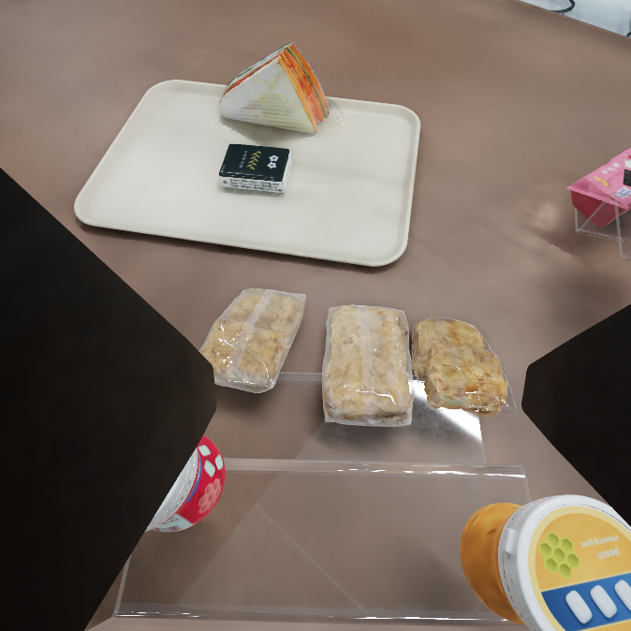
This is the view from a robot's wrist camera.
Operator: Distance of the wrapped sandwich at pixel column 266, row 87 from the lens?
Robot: About 45.2 cm.
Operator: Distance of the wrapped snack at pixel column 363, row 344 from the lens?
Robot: About 32.8 cm.
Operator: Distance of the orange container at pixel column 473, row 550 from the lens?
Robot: About 19.9 cm.
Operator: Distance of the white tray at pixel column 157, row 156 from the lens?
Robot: About 49.6 cm.
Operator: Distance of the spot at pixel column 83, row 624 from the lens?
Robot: About 5.0 cm.
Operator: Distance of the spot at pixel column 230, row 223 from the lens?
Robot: About 44.3 cm.
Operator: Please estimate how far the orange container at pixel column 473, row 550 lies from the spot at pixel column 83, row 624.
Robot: About 20.1 cm.
